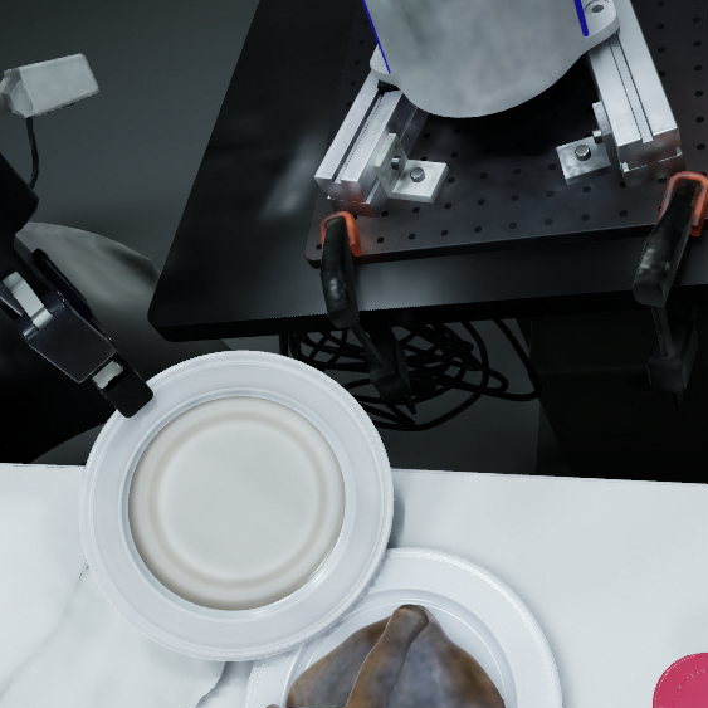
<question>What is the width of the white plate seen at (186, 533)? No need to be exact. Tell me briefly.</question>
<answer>19 cm or so.</answer>
